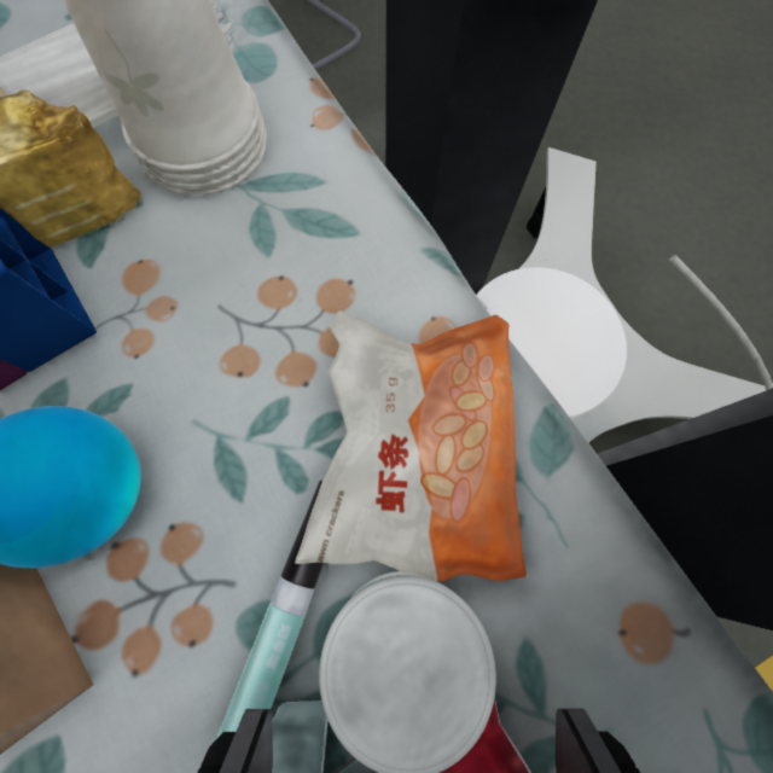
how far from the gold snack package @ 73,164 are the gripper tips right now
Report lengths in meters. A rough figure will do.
about 0.27 m

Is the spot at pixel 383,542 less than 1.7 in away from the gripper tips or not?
no

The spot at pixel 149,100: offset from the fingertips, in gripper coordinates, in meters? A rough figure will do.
left: 0.12 m, up: 0.23 m and forward: 0.09 m

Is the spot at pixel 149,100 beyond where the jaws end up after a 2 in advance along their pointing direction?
yes

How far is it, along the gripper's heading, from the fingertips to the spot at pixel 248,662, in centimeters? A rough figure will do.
about 5 cm

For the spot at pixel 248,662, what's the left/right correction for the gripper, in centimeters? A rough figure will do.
left: 6 cm

